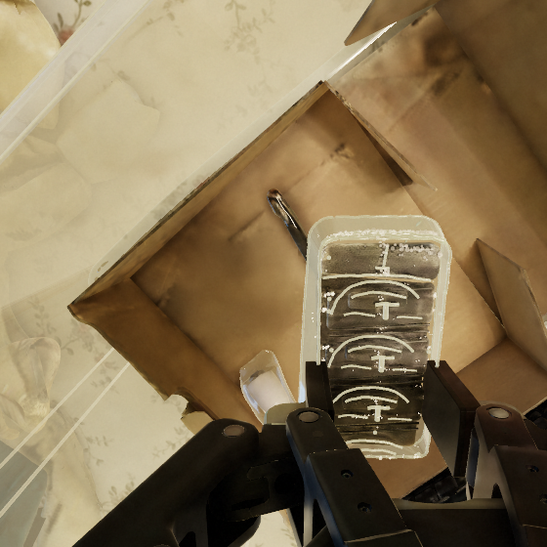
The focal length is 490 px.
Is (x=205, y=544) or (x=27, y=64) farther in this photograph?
(x=27, y=64)

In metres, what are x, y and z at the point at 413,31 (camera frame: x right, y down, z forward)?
(0.106, -0.183, 0.371)

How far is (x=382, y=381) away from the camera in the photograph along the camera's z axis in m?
0.163

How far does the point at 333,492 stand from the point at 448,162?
36.6 cm

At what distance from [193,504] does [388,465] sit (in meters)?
0.372

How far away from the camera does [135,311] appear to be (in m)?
0.424

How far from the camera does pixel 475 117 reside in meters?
0.382

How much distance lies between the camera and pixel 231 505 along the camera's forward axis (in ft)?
0.364

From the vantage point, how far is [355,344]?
0.159 m

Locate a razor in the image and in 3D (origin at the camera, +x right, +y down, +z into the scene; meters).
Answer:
(294, 224), at (0.018, -0.042, 0.417)

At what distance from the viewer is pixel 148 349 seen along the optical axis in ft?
1.306

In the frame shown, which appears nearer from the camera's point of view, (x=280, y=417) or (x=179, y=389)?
(x=280, y=417)

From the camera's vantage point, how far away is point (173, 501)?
90 mm

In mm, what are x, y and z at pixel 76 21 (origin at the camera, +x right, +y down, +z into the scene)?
(-162, -207, 425)

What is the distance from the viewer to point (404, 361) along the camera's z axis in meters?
0.159

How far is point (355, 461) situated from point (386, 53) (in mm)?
362

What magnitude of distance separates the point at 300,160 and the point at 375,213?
7.9 centimetres

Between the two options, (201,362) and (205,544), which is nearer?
(205,544)
